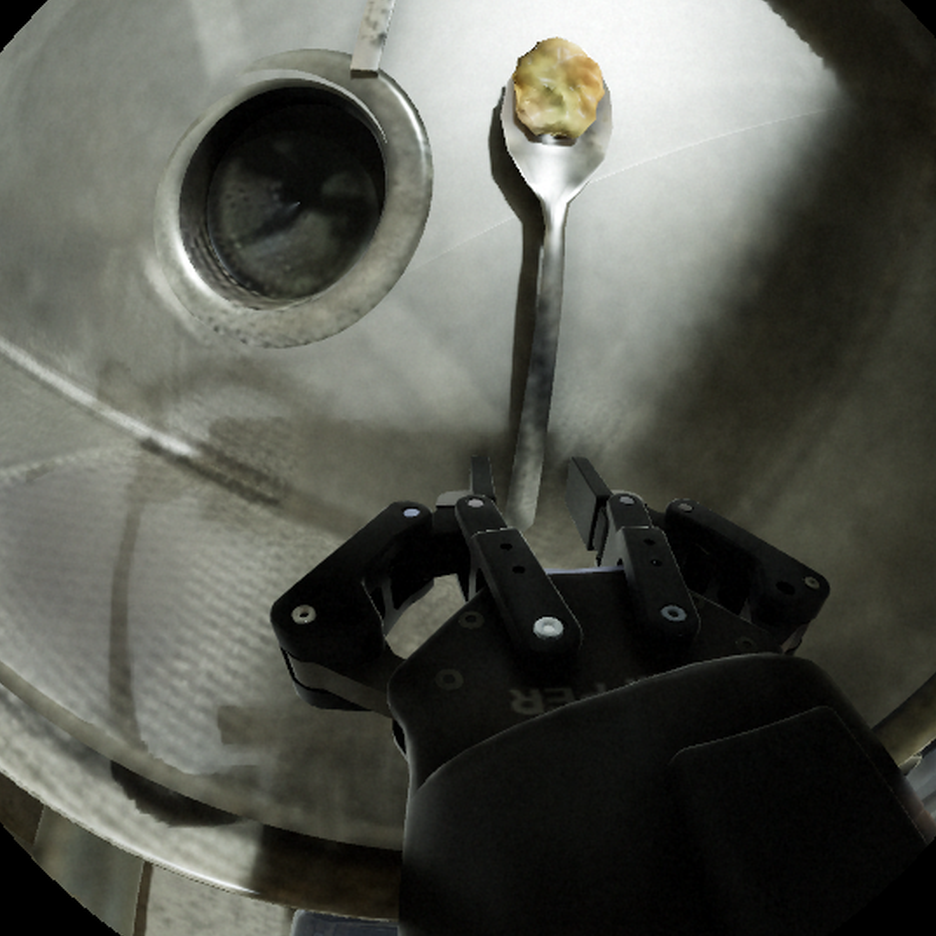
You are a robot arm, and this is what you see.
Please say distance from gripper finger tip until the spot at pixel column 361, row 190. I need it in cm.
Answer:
The gap is 13.4 cm.
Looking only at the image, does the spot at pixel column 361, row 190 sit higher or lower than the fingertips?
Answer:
The spot at pixel column 361, row 190 is higher in the image.
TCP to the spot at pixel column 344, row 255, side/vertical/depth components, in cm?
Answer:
Should be 7.3 cm to the left, 9.1 cm up and 1.4 cm forward.
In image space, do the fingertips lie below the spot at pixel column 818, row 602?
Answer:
No.
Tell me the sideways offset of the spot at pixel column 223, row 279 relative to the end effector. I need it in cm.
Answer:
It comes to 12.4 cm to the left.
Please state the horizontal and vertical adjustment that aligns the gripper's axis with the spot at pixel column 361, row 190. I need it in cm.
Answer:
The alignment correction needed for the spot at pixel column 361, row 190 in the tool frame is 6.5 cm to the left and 11.6 cm up.
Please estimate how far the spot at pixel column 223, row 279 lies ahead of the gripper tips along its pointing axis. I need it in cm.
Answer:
Still 0.6 cm.
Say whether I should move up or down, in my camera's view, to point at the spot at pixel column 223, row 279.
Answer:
In the picture, up.
